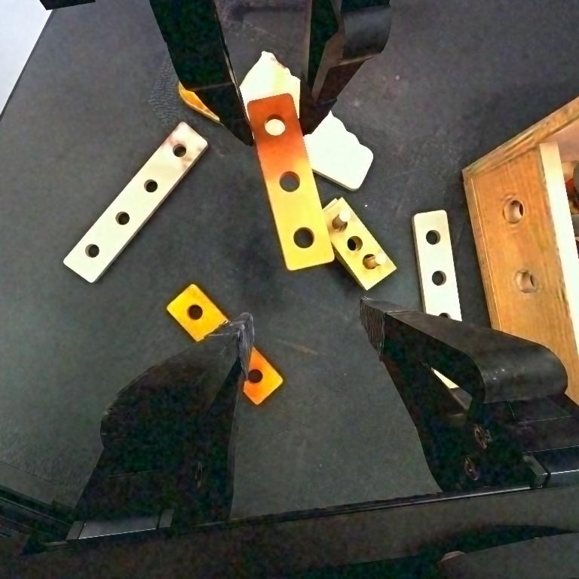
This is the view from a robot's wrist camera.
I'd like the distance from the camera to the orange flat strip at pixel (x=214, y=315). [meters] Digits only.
0.247
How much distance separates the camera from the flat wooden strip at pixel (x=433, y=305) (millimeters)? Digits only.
257
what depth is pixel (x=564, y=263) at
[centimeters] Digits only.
19.3
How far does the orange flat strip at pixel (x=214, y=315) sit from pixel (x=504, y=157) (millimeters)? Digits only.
246
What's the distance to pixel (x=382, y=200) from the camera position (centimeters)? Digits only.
26.1
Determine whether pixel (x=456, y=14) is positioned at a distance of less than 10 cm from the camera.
no
